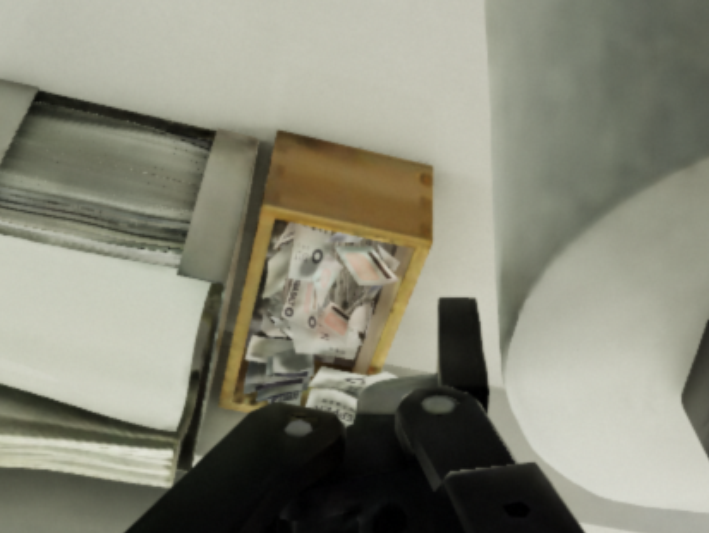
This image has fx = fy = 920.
Operator: What's the z-distance of the silver napkin holder @ (2, 109) from the camera?
Robot: 0.478 m
Operator: What's the depth of the surface at (352, 526) in this frame?
Robot: 0.122 m
Operator: does the wooden box @ (254, 380) exceed 1 m in distance from the camera
Answer yes or no.
Robot: No
Operator: Pick the nearer of the surface at (376, 511) and the white packet @ (328, 343).
Robot: The surface at (376, 511)
Operator: Given the surface at (90, 164) and the surface at (445, 293), return the one closer to the camera.
Robot: The surface at (90, 164)
Operator: Let me know the depth of the salt packet @ (294, 306).
Robot: 0.526 m
Operator: How far into the scene is the surface at (586, 124), counting from the camera?
Robot: 0.156 m
Operator: Find the distance between the surface at (536, 165) and the camera.
Robot: 0.166 m
